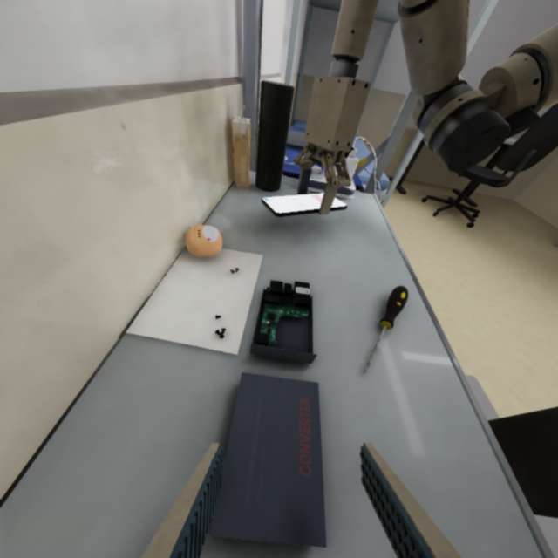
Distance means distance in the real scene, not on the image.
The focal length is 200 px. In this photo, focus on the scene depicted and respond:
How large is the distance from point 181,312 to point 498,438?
58.4 centimetres

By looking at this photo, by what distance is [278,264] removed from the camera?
33.3 cm

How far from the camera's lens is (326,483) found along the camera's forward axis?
6.42 inches

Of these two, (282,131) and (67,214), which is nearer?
(67,214)

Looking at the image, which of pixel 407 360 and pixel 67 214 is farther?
pixel 407 360

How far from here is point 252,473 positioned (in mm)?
143

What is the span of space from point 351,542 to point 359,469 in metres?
0.041

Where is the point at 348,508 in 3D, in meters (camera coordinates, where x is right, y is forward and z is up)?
(0.053, 0.155, -0.176)

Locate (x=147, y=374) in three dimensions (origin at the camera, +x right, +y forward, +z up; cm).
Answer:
(-12.8, 19.8, -9.3)

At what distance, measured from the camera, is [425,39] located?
257 millimetres

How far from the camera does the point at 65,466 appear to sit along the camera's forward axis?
0.150 metres

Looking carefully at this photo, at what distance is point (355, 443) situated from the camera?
7.24 inches

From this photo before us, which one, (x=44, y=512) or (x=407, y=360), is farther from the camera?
(x=407, y=360)

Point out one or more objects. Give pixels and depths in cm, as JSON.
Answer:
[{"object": "smartphone", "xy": [296, 205], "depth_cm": 38.0}, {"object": "grey enclosure cover", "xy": [254, 472], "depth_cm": 14.3}, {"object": "tan carton", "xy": [244, 138], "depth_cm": 43.0}, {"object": "grey enclosure base tray", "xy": [287, 344], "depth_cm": 23.8}, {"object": "orange rounded gadget", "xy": [209, 236], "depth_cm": 30.7}, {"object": "white rectangular sheet", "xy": [178, 317], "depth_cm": 24.1}]

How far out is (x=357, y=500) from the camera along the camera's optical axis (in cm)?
15.9

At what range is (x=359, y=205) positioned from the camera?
535 millimetres

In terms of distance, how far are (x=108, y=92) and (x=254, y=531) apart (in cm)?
33.8

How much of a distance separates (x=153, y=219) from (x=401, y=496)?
0.985 feet
